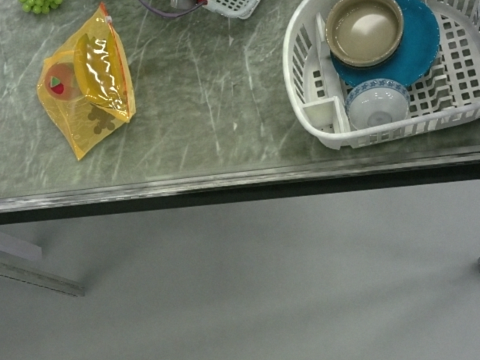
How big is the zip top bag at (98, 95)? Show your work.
True span ≈ 21.2 cm
Edge pixels: (64, 42), (119, 126)
Span in pixels = √((119 − 64)² + (126 − 42)²) = 100 px
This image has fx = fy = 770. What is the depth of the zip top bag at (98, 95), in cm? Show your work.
Depth = focal length × true span ÷ span in pixels = 770 × 21.2 ÷ 100 = 163.2 cm
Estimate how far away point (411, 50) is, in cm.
149.5
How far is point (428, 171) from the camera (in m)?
1.590
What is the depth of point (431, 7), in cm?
156.7
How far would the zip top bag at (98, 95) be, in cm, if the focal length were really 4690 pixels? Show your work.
Depth = focal length × true span ÷ span in pixels = 4690 × 21.2 ÷ 100 = 994.3 cm
